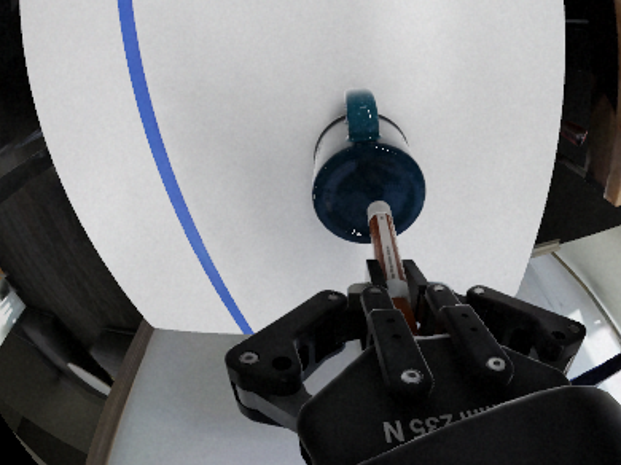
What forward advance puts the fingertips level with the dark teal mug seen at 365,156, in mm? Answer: 58
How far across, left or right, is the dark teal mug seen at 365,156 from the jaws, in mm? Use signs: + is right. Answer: -8
